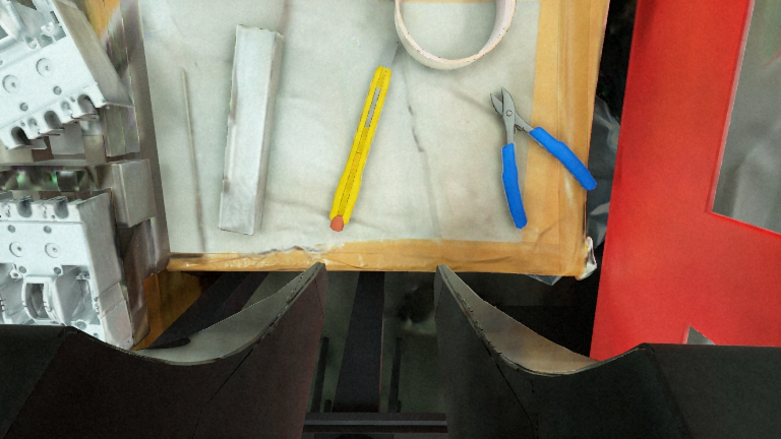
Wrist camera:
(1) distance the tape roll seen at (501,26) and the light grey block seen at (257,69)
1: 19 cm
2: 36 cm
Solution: 1
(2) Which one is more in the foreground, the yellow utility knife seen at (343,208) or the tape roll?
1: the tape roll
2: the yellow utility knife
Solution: 1
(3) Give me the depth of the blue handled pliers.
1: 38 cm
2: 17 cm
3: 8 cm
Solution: 1
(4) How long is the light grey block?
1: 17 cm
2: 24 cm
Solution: 1
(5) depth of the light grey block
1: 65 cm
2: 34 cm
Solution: 2
